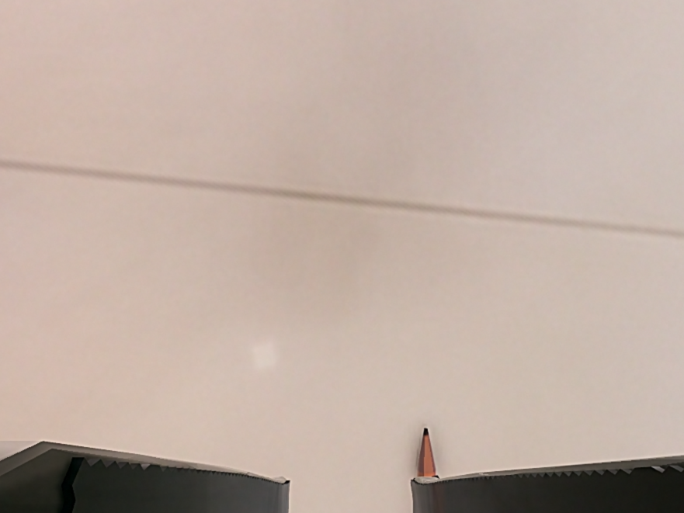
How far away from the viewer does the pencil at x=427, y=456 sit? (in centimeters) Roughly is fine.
About 18 cm from the camera.
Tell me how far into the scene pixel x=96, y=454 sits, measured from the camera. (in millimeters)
Depth: 18 mm.
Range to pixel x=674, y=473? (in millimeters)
Roughly 22 mm from the viewpoint.
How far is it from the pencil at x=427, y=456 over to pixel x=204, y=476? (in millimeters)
Close to 172 mm.
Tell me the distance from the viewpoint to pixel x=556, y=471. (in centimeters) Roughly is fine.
3 cm.
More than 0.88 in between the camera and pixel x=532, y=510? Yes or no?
yes
